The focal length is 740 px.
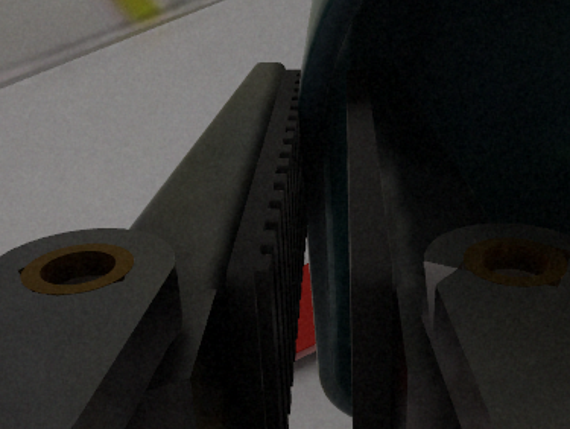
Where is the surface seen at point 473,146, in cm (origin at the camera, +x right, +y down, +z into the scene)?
(4.7, -1.7, 17.8)

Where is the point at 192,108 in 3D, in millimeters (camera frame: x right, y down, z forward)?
(-35, -41, 299)

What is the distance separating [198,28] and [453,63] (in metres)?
0.176

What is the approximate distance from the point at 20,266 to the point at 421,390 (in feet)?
0.077

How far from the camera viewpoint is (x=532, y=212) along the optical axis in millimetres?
200

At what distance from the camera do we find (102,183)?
0.289m

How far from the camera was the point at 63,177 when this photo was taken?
0.954 ft

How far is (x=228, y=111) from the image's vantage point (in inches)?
3.43

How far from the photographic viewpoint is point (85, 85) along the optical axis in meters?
0.304

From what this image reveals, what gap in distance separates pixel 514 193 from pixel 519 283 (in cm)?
16.5

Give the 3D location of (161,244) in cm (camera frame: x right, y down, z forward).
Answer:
(-0.7, 0.2, 4.6)

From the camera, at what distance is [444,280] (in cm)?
4.0

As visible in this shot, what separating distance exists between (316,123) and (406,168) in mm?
25

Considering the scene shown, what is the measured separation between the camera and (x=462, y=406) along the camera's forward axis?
34 mm

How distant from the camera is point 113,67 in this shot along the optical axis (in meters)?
0.307

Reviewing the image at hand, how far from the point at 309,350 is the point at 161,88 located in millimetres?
121

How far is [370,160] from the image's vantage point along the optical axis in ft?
0.240
